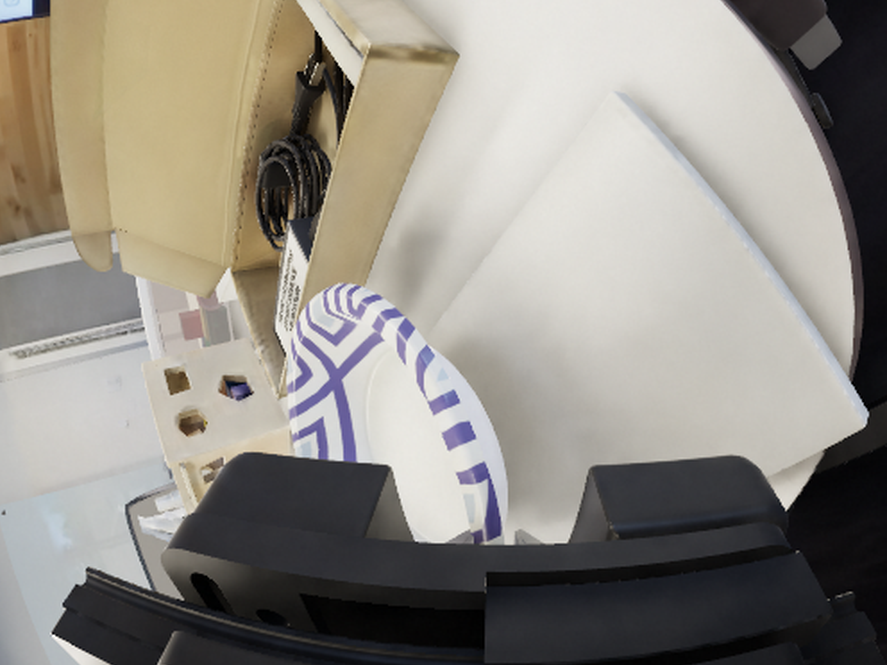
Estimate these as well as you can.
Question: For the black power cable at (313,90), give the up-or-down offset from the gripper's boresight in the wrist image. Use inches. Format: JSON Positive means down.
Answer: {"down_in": -5.7}

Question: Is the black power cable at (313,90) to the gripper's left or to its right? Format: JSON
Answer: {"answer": "left"}

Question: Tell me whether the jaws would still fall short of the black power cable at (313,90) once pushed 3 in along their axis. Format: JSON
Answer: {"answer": true}

